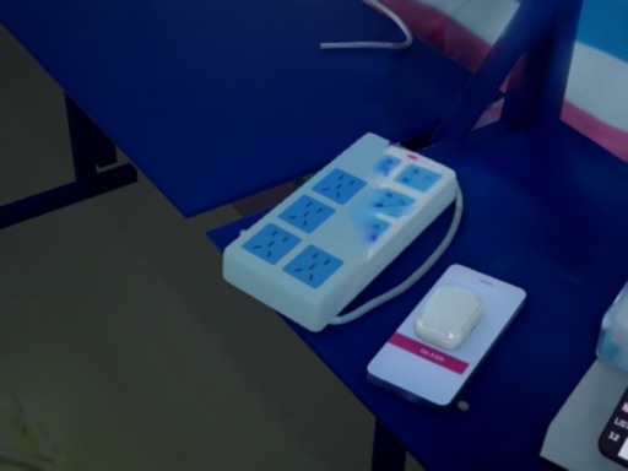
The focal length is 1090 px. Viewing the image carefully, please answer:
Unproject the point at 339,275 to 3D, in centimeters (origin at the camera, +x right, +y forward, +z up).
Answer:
(2.0, 85.2, -3.1)

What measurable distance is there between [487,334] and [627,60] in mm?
381

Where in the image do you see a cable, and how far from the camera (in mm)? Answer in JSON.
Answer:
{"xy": [335, 44], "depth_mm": 1194}

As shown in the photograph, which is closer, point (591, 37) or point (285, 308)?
point (285, 308)

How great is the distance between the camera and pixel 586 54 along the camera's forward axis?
110.7 centimetres

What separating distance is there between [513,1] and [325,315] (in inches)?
19.67

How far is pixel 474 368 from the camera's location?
2.641ft

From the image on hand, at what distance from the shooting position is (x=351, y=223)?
2.964 feet

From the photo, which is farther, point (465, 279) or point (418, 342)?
point (465, 279)

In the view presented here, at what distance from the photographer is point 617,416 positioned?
75.5cm

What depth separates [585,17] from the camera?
1096mm

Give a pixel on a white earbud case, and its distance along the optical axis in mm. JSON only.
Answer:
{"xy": [461, 312], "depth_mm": 822}

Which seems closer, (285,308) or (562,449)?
(562,449)

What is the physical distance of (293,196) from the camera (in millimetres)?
931

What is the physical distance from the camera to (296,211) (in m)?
0.915

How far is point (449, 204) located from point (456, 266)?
94mm

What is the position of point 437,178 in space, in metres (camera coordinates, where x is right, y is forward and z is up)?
(0.108, 0.957, 0.050)

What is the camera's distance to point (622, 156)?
111.1cm

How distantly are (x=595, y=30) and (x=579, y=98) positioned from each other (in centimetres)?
7.7
